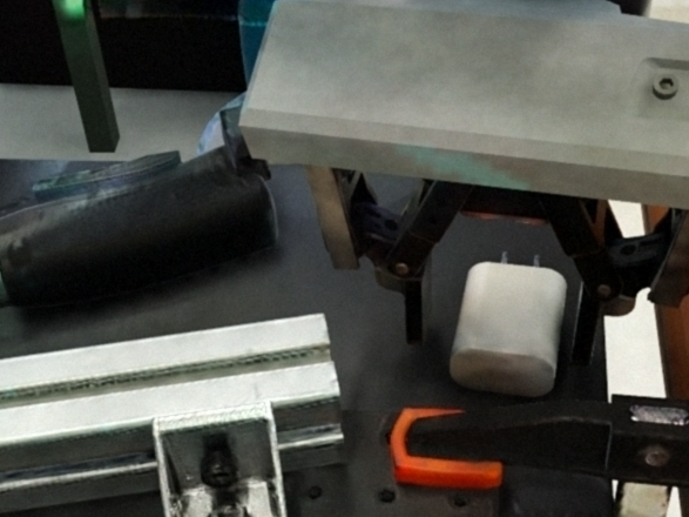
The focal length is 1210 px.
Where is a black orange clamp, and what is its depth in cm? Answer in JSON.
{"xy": [644, 444], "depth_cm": 39.2}
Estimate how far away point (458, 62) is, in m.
0.29
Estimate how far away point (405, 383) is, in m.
0.47
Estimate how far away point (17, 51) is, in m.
1.95
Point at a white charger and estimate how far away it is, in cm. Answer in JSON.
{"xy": [508, 296], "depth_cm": 46.4}
